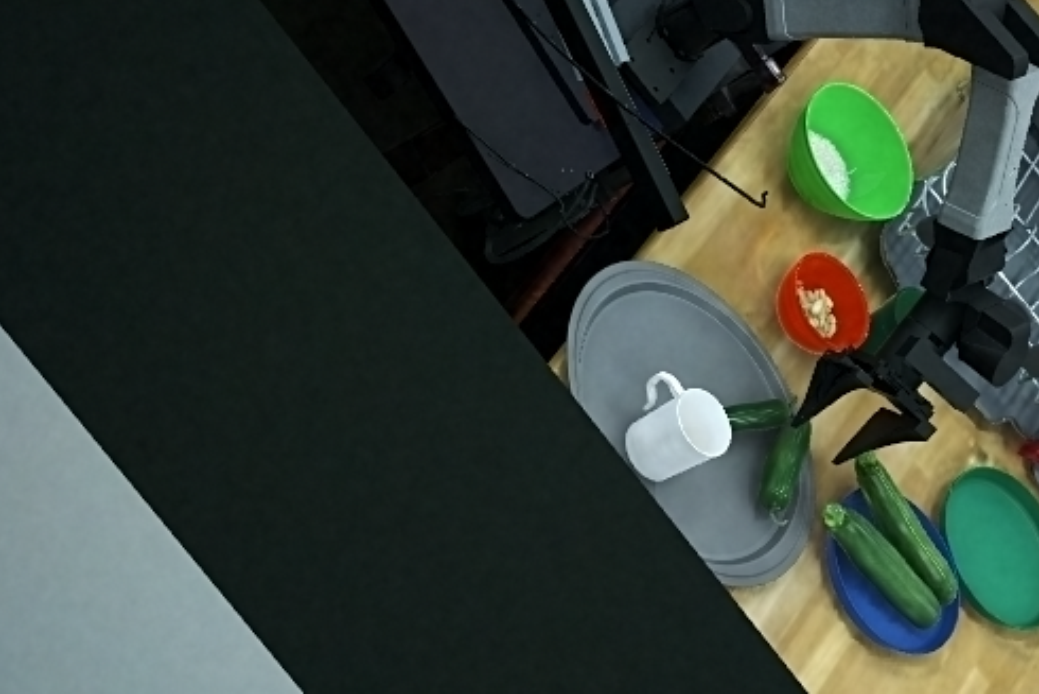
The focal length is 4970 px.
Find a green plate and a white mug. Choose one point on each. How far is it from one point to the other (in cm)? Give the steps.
Green plate: pixel (989, 567), depth: about 530.2 cm
White mug: pixel (702, 421), depth: about 498.7 cm
Gap across the image: about 34.8 cm
Depth gap = 530.2 - 498.7 = 31.5 cm
Distance = sqrt(gap across the image^2 + depth gap^2) = sqrt(34.8^2 + 31.5^2) = 46.9 cm
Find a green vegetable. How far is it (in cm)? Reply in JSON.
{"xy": [779, 461], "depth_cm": 508.2}
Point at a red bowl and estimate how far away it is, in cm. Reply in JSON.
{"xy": [819, 266], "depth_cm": 524.2}
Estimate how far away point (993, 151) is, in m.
4.951
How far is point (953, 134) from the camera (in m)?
5.414
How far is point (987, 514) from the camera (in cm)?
533.4
